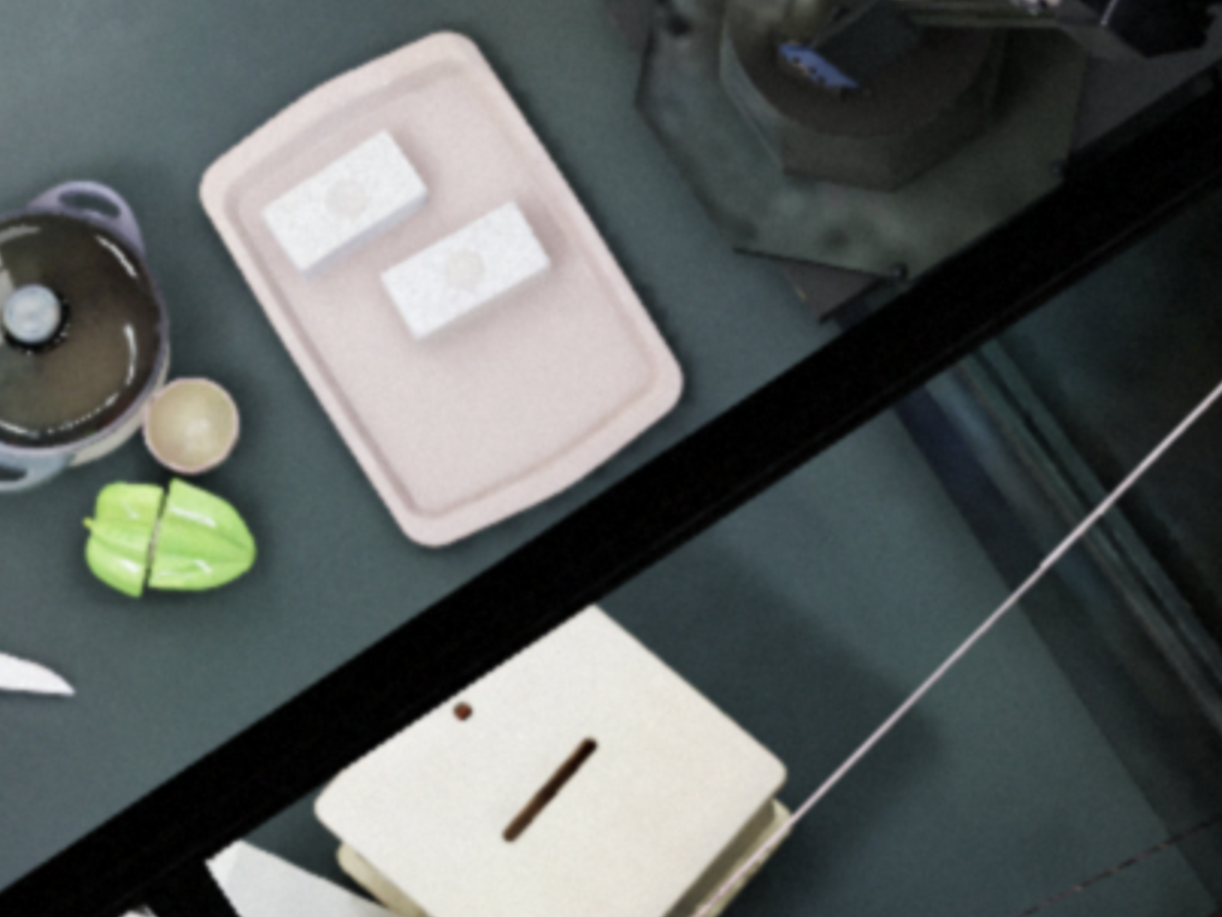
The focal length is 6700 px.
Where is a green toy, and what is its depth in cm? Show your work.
Location: (125, 540)
Endpoints: (88, 543), (247, 528)
Apparent span = √((247 - 88)² + (543 - 528)²) = 160 px
Actual span ≈ 7.3 cm
Distance from the camera = focal length × actual span / apparent span = 6700 × 7.3 / 160 = 305.7 cm
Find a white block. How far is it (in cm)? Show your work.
Location: (415, 285)
Endpoints: (399, 313), (535, 237)
Apparent span = √((535 - 399)² + (313 - 237)²) = 156 px
Actual span ≈ 7.2 cm
Distance from the camera = focal length × actual span / apparent span = 6700 × 7.2 / 156 = 309.2 cm
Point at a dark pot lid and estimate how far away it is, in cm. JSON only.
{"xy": [52, 364], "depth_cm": 306.1}
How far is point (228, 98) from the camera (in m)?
3.17
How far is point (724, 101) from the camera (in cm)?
313.1
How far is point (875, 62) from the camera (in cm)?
297.7
